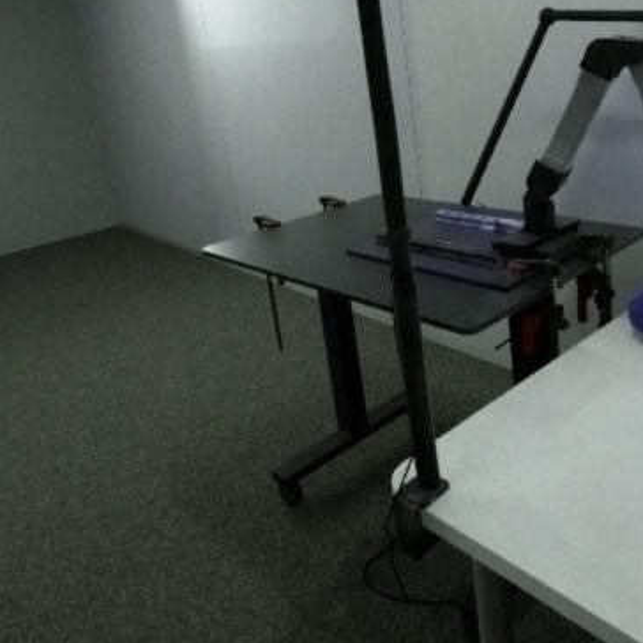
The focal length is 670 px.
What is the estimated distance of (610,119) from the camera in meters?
1.710

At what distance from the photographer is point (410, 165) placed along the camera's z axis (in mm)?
2465

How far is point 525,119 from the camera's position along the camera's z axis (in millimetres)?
1949

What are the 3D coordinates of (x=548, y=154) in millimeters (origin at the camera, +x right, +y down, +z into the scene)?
(428, -312, 1186)

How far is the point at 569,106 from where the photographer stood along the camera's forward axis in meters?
1.130

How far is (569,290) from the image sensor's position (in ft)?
6.758

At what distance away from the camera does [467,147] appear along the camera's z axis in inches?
86.39

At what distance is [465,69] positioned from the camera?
2.072 meters

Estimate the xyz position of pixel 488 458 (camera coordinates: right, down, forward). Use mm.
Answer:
(233, 182, 937)

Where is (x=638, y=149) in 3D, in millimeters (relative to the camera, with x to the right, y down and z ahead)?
(865, -463, 1675)

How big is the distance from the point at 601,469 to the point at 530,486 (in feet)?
0.320

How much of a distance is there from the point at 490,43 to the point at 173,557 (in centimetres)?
167.6

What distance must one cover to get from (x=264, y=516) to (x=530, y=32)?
5.078 ft

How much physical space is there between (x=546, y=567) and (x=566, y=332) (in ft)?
4.963

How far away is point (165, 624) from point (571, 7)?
5.956 feet

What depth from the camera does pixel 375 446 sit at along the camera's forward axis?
2.146m

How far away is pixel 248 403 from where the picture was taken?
2529 millimetres
